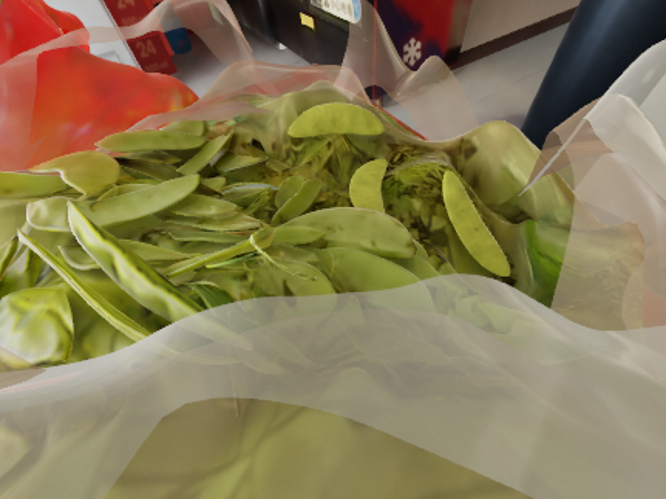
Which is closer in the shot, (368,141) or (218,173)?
(218,173)

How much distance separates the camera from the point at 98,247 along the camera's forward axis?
111 millimetres

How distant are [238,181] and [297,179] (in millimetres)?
44

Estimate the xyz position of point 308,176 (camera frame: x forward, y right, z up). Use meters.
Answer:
(0.222, -0.018, 0.055)

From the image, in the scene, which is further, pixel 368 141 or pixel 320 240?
pixel 368 141

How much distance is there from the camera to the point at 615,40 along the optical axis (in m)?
0.41

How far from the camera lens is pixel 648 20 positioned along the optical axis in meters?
0.38

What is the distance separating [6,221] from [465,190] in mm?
279

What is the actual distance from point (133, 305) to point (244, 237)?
0.172ft

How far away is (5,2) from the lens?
0.650 ft

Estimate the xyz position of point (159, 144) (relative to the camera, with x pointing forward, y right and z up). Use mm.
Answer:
(204, -119, 73)

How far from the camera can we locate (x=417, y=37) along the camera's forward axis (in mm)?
1562

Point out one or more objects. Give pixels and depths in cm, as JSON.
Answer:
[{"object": "green pea pod", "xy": [371, 183], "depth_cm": 21.8}, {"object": "loose pea pod", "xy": [142, 141], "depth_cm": 20.3}]

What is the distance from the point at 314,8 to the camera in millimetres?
1672

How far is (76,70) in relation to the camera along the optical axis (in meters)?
0.23

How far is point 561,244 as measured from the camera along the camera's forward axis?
0.721ft

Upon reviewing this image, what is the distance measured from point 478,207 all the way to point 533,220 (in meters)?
0.05
